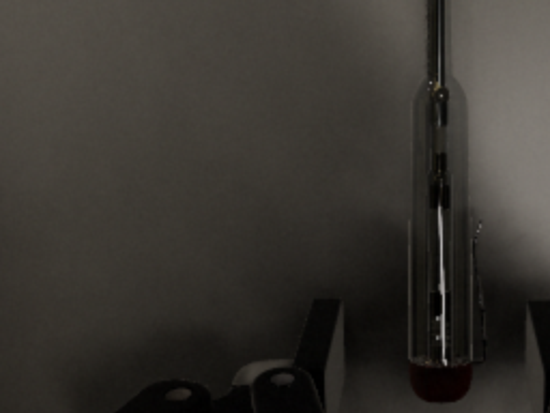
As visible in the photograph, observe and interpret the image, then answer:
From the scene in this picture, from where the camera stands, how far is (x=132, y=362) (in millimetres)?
231

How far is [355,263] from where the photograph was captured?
220 mm

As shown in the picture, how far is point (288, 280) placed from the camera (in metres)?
0.22

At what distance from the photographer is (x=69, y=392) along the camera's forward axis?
0.768 feet

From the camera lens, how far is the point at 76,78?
0.753 feet

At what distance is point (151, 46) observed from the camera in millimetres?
226

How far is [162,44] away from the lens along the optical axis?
0.739 ft

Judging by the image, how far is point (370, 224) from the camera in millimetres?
219

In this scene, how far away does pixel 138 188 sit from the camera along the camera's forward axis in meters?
0.23
